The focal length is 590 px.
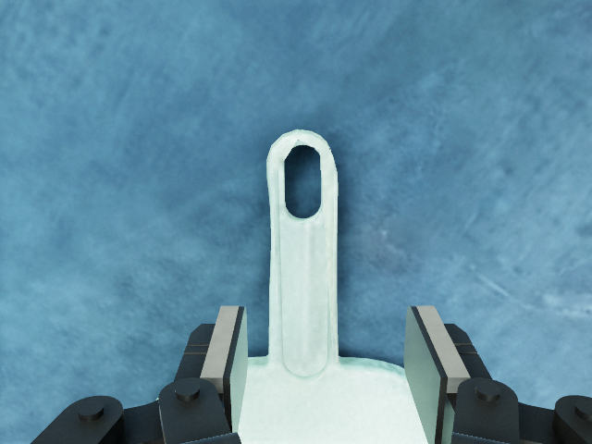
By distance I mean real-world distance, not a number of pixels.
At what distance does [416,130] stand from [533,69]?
0.037m

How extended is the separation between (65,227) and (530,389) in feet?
0.547

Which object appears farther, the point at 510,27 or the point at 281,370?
the point at 281,370

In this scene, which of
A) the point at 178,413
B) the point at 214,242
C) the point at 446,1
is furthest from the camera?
the point at 214,242

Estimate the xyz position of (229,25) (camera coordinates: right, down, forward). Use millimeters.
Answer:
(-19, -56, 167)

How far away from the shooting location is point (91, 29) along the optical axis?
6.56 inches

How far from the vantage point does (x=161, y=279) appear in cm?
19.2

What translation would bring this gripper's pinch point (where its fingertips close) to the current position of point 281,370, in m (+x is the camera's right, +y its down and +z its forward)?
(-0.013, 0.015, 0.031)

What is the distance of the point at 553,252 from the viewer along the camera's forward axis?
190mm

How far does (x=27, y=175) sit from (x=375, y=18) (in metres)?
0.114

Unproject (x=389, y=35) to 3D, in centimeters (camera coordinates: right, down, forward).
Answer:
(2.7, -5.3, 16.8)

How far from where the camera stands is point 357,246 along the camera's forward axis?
0.619 ft

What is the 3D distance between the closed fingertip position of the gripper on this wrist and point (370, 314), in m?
0.037

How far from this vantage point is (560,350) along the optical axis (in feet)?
0.662

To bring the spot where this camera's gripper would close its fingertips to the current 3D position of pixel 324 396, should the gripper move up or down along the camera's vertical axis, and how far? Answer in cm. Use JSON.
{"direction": "down", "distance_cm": 2.5}

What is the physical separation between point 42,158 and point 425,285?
0.417 feet

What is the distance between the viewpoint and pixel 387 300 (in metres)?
0.195

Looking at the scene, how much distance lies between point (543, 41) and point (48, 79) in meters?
0.143

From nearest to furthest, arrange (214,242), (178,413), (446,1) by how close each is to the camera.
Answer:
(178,413) < (446,1) < (214,242)

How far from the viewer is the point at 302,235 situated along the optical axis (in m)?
0.181

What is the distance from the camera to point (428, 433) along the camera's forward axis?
0.462 ft

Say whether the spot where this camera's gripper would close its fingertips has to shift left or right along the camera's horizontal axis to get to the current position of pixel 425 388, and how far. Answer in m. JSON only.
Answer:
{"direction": "right", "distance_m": 0.023}

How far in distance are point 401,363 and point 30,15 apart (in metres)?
0.158

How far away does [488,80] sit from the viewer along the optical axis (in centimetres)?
17.2

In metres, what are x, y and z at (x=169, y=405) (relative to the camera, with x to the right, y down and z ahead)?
(-0.025, 0.037, 0.119)

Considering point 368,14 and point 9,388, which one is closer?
point 368,14
